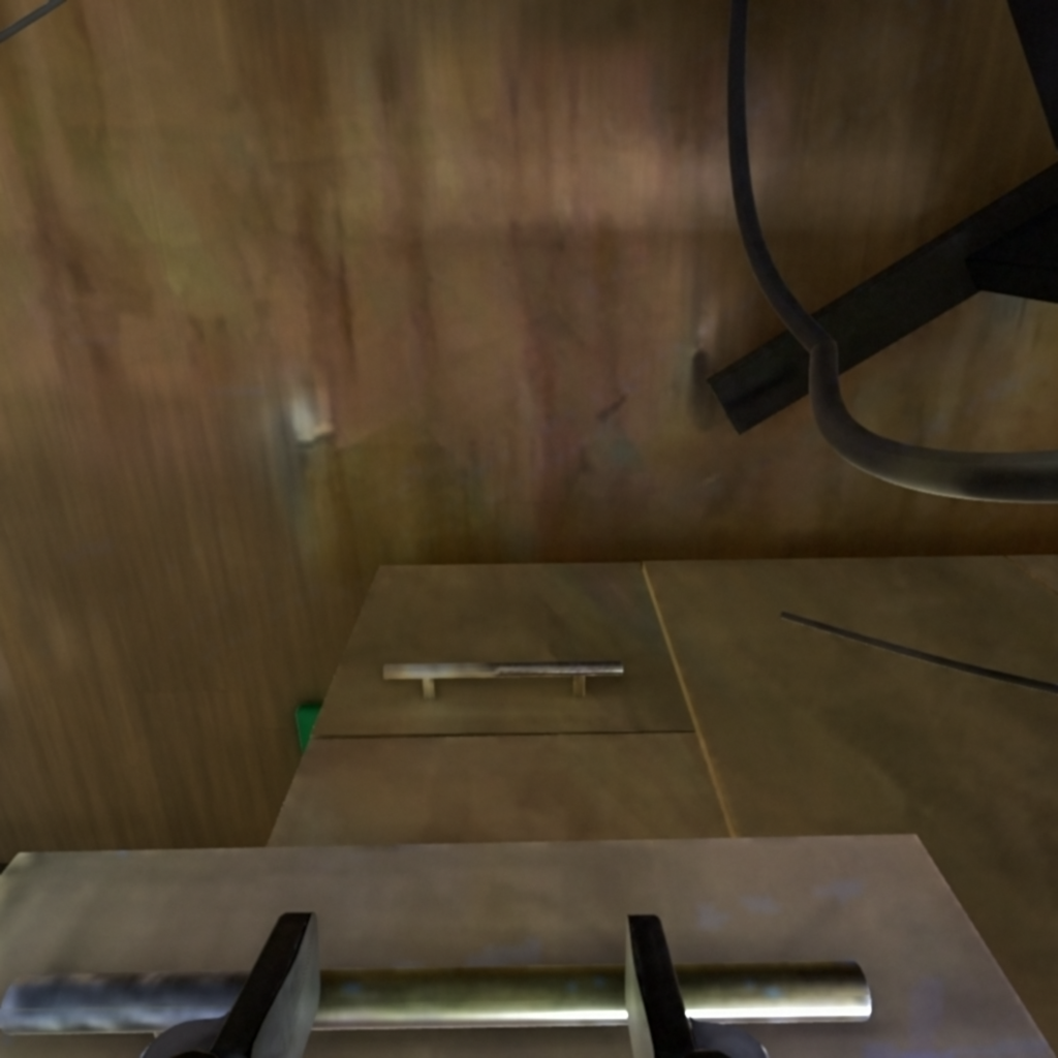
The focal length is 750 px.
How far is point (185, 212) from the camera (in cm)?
79.4
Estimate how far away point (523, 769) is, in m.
0.546
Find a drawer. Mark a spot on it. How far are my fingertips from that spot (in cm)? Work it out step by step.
Where the fingertips would meet: pixel (473, 933), depth ≈ 16.1 cm
Drawer: pixel (528, 653), depth ≈ 68.9 cm
Forward = object depth − fingertip depth = 68.9 − 16.1 = 52.8 cm
Right of the fingertips ≈ 1.2 cm
Down from the fingertips ≈ 2.8 cm
Straight-line distance = √(forward² + right² + down²) = √(52.8² + 1.2² + 2.8²) = 52.9 cm
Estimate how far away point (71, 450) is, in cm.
89.5
